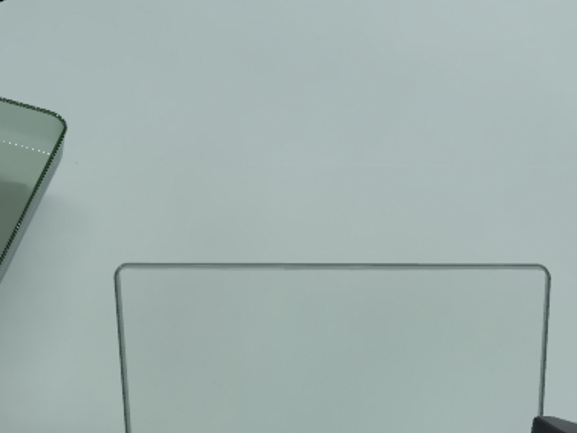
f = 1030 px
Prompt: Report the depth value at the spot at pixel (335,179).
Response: About 35.9 centimetres

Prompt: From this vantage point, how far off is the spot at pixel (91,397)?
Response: About 28.5 centimetres

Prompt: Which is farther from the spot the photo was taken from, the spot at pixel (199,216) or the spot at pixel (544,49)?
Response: The spot at pixel (544,49)

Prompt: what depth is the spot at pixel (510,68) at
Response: About 42.3 centimetres

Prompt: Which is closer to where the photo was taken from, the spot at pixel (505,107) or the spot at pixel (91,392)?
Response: The spot at pixel (91,392)

